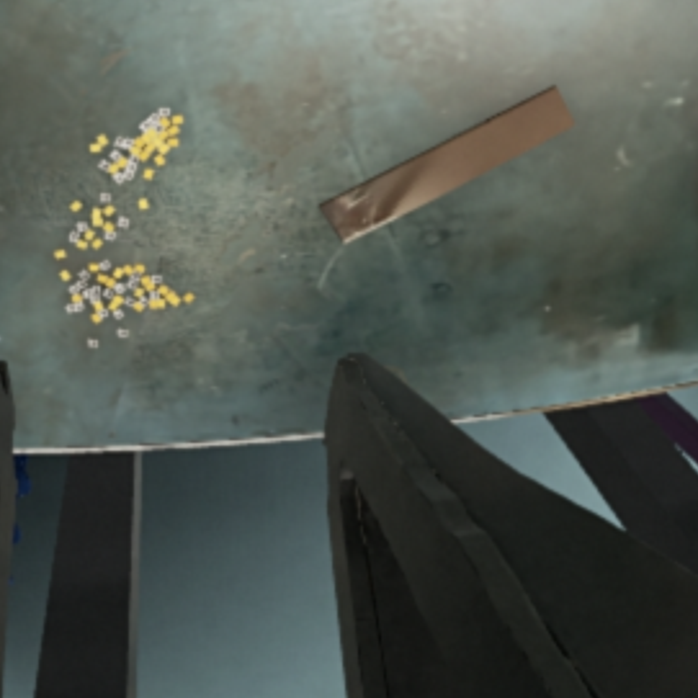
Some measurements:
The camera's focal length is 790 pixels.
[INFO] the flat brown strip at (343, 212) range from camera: 0.279 m
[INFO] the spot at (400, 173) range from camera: 0.276 m
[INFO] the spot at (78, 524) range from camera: 0.554 m
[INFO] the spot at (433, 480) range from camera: 0.068 m
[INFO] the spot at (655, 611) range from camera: 0.050 m
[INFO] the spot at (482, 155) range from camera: 0.280 m
